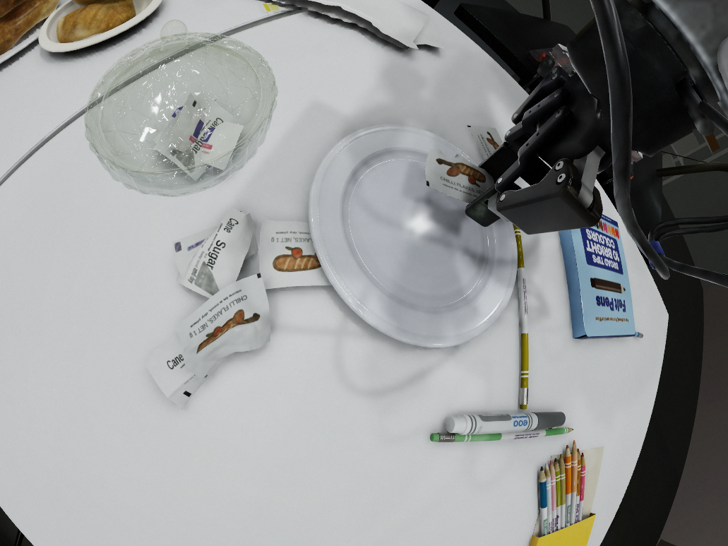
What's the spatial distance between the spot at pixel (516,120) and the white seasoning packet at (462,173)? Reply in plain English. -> Estimated: 6 centimeters.
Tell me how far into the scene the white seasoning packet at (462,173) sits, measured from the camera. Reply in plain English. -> It's roughly 22 centimeters from the lens.
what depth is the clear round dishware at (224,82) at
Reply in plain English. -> The depth is 14 centimeters.
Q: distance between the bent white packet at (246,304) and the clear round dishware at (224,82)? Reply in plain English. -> 13 centimeters
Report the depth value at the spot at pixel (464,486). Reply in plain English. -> I'd estimate 21 centimeters.
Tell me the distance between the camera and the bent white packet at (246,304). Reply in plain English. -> The depth is 18 centimeters.
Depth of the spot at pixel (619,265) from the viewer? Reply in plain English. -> Roughly 35 centimeters from the viewpoint.
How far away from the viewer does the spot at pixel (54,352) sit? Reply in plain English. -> I'd estimate 13 centimeters.
